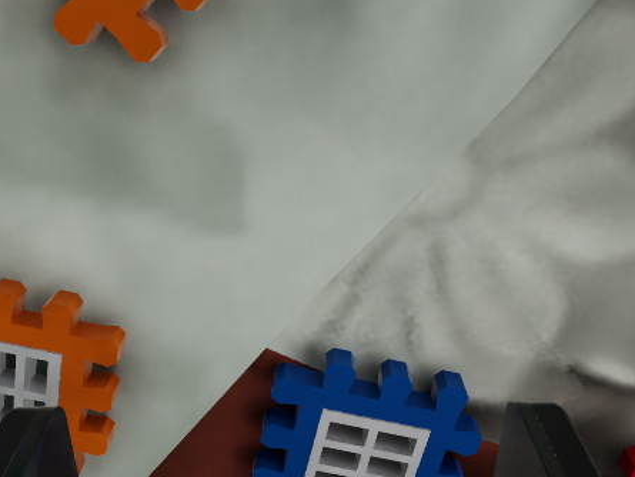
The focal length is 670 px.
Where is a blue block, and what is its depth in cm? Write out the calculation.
Position in the image: (393, 450)
Endpoints: (262, 429), (479, 429)
Apparent size = 479 - 262 = 217 px
Actual size ≈ 4.8 cm
Distance = focal length × actual size / apparent size = 670 × 4.8 / 217 = 14.8 cm
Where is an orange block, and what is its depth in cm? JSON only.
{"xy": [69, 382], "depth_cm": 14.7}
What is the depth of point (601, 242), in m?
0.14
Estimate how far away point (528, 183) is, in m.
0.13
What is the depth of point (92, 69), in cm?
12.6
